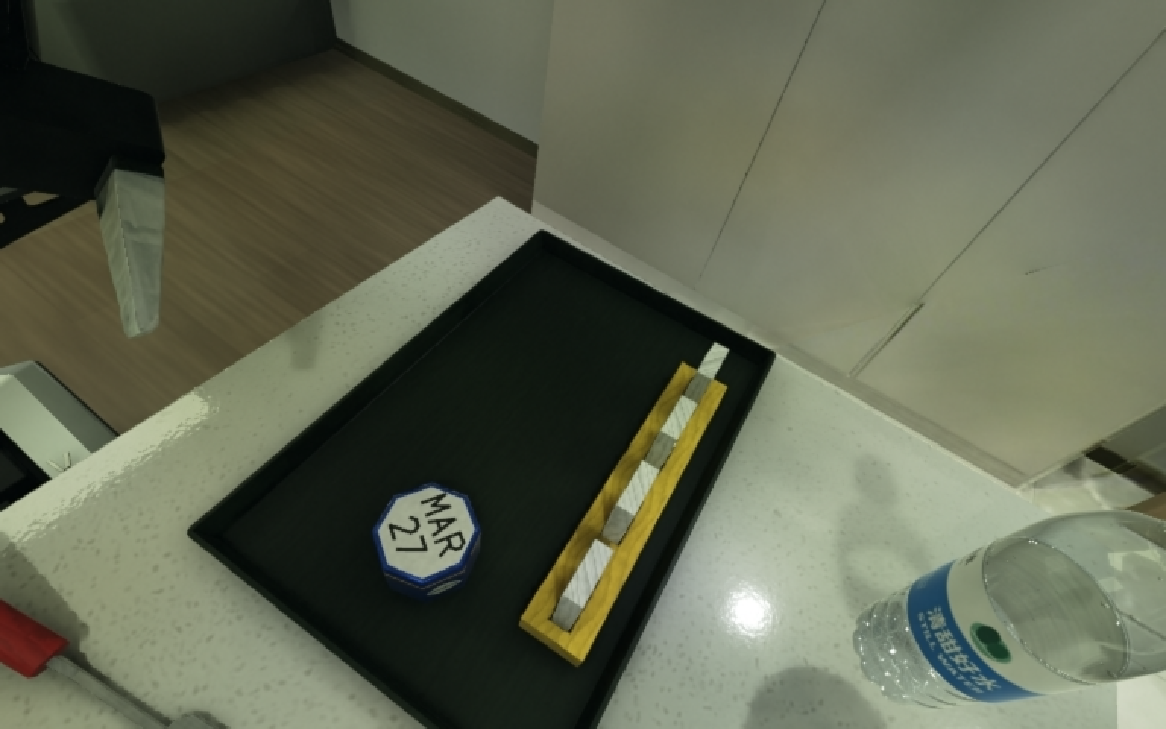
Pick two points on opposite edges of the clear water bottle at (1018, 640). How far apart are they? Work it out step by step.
Real size ≈ 7.3 cm
Edges: (1001, 537), (1028, 698)
Apparent size = √((1028 − 1001)² + (698 − 537)²) = 163 px
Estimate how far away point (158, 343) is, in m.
1.352
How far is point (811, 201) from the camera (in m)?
1.334
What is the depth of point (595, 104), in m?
1.505
